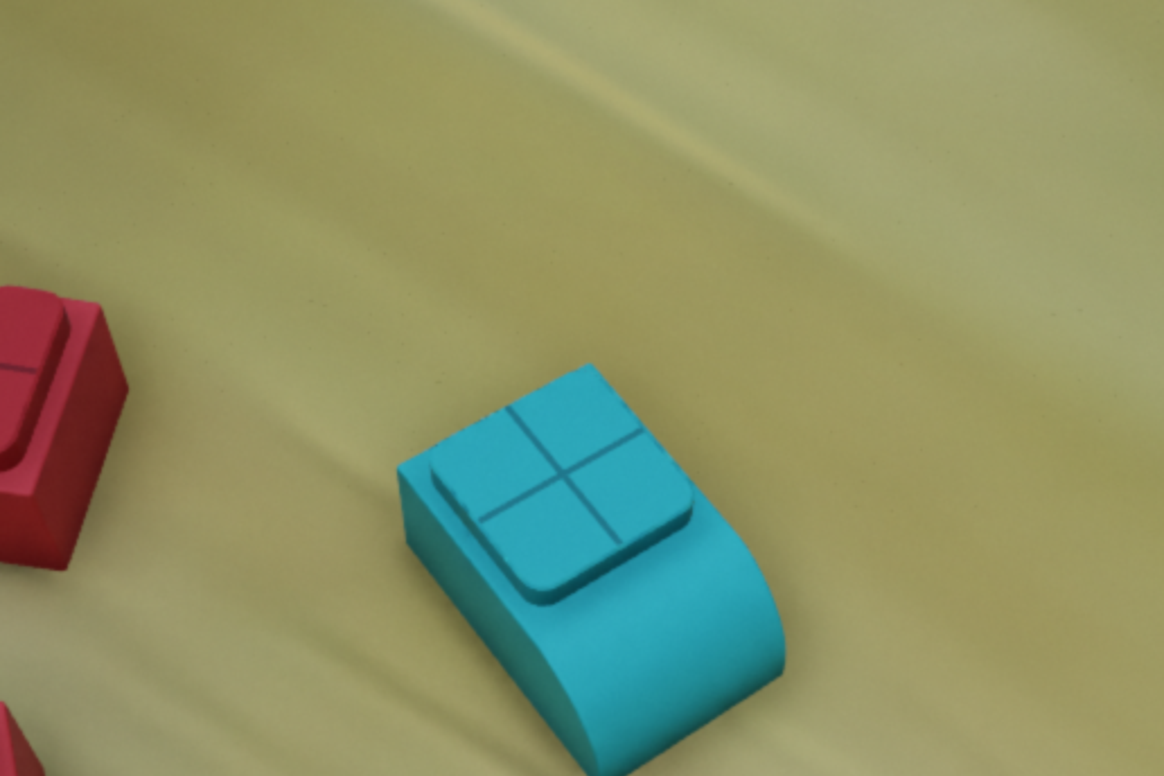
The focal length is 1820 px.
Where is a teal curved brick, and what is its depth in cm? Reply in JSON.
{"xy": [551, 540], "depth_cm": 23.3}
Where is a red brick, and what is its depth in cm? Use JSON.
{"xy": [43, 422], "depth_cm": 23.6}
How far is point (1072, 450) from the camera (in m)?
0.281
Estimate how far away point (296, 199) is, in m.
0.283
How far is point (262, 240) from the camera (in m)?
0.278
